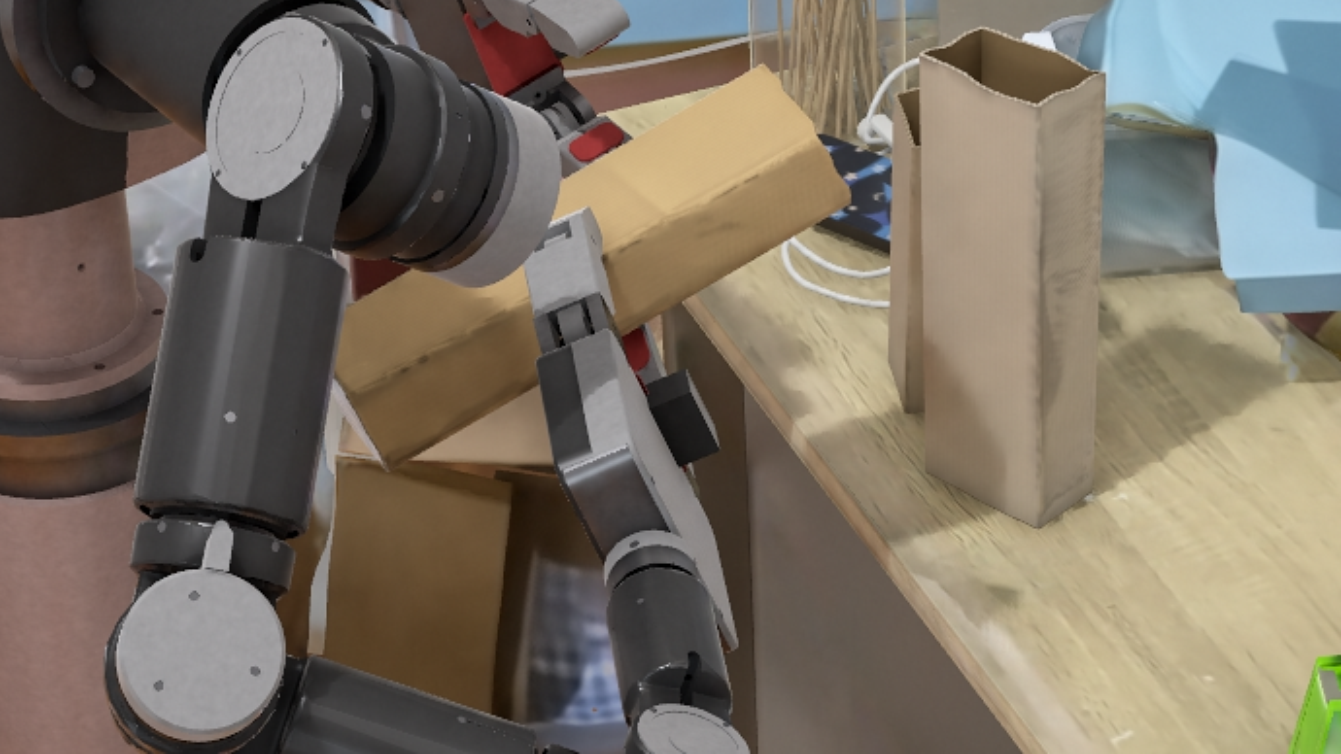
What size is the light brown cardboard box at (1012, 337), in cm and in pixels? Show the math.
Real size ~ 28.2 cm
Endpoints: (1012, 37), (1012, 516)
Apparent size = 516 - 37 = 479 px
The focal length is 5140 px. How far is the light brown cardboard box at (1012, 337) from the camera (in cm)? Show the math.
Depth = focal length * real size / apparent size = 5140 * 28.2 / 479 = 302.6 cm
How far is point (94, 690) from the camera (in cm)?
292.7
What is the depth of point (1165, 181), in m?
3.11
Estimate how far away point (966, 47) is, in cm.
286.3
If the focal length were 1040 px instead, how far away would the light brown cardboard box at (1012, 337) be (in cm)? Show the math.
Depth = focal length * real size / apparent size = 1040 * 28.2 / 479 = 61.2 cm
